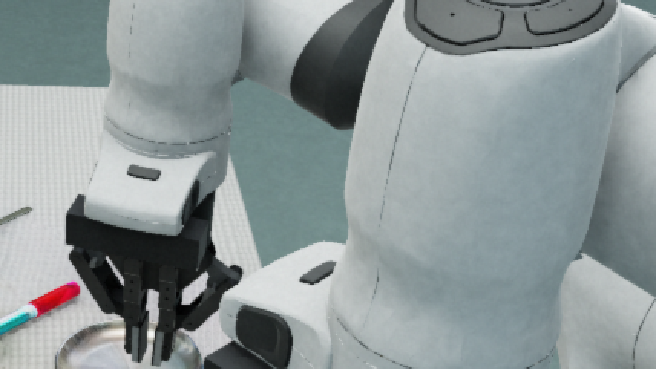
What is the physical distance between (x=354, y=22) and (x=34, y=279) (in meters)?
0.606

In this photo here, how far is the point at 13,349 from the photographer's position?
3.915ft

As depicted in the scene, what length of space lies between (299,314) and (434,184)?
100mm

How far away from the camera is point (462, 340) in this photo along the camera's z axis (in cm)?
43.4

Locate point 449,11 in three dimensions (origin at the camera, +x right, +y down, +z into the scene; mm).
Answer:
(39, -55, 402)

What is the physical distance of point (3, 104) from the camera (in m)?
1.618

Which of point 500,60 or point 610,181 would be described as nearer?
point 500,60

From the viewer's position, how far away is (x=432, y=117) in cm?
39.9

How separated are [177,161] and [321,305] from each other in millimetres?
374

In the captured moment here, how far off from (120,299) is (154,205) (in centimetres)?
16.8

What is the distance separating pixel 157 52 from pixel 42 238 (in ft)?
2.012

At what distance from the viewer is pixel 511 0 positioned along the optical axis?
40.3 cm

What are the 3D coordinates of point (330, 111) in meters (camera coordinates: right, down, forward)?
(0.002, -0.049, 0.844)

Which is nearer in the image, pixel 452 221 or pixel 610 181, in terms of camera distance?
pixel 452 221

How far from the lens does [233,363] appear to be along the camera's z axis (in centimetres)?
50.6

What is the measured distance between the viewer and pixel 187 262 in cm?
83.9

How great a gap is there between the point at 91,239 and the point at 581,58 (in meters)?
0.513

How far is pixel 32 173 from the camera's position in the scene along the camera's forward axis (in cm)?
147.9

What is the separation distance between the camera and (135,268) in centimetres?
92.2

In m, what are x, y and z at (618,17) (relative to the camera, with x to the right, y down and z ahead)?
(0.093, -0.054, 0.405)
